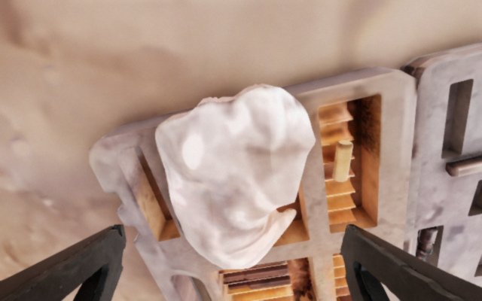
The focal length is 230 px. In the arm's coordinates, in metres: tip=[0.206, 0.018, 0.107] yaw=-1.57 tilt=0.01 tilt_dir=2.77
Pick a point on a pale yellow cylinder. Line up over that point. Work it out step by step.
Pale yellow cylinder: pixel (337, 176)
Going straight down, the gripper lands at: (234, 201)
Offset right in the picture ≈ 0.065 m
Offset up in the picture ≈ -0.002 m
Picture right, in the arm's axes = (cos(yaw), sin(yaw)) = (cos(-1.57), sin(-1.57)) = (0.001, -1.000)
Picture up, in the arm's axes = (-sin(yaw), cos(yaw)) = (1.000, 0.001)
Move = offset right * picture right + offset up * picture up = 0.065 * (0.001, -1.000) + (-0.002) * (1.000, 0.001) = (-0.002, -0.065) m
Target = tip + move = (0.206, 0.018) + (-0.002, -0.065) = (0.204, -0.047) m
Distance to move = sqrt((-0.002)^2 + (-0.065)^2) = 0.065 m
Lined up already (within 0.02 m)? 0.065 >= 0.02, so no
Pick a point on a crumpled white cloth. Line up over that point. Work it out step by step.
Crumpled white cloth: pixel (244, 161)
Going straight down, the gripper lands at: (234, 201)
Offset right in the picture ≈ 0.005 m
Offset up in the picture ≈ 0.023 m
Picture right, in the arm's axes = (cos(yaw), sin(yaw)) = (cos(-1.57), sin(-1.57)) = (0.001, -1.000)
Picture up, in the arm's axes = (-sin(yaw), cos(yaw)) = (1.000, 0.001)
Move = offset right * picture right + offset up * picture up = 0.005 * (0.001, -1.000) + 0.023 * (1.000, 0.001) = (0.023, -0.005) m
Target = tip + move = (0.206, 0.018) + (0.023, -0.005) = (0.229, 0.013) m
Distance to move = sqrt(0.023^2 + (-0.005)^2) = 0.024 m
Lined up already (within 0.02 m)? 0.024 >= 0.02, so no
